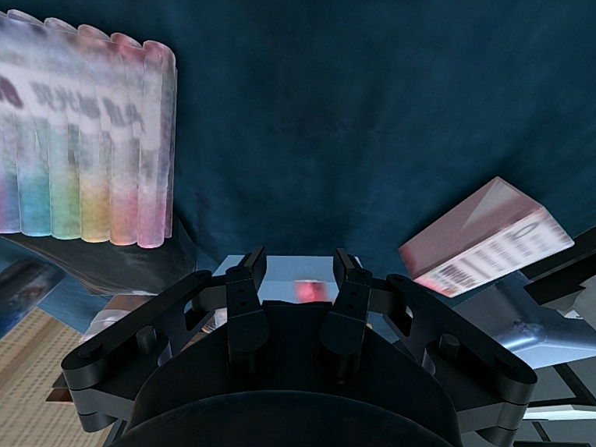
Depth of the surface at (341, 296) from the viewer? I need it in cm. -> 7.8 cm.
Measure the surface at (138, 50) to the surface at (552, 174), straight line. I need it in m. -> 0.289 m.
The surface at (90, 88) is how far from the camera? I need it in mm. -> 99 mm.
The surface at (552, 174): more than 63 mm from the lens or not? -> Yes.
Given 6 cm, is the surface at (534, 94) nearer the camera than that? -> No.
